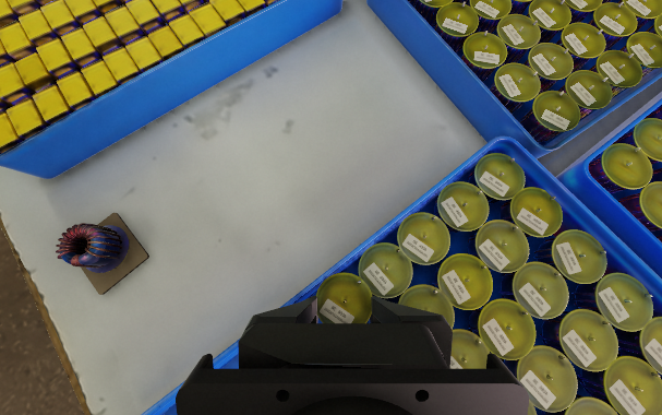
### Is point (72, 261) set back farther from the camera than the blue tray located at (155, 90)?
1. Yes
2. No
2

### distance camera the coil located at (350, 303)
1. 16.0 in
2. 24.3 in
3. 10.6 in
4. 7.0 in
4

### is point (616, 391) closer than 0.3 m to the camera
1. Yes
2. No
1

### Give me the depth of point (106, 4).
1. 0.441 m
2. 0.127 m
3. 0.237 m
3

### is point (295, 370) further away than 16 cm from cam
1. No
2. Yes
1

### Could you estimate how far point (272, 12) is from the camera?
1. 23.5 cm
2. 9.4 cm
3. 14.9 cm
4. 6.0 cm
1

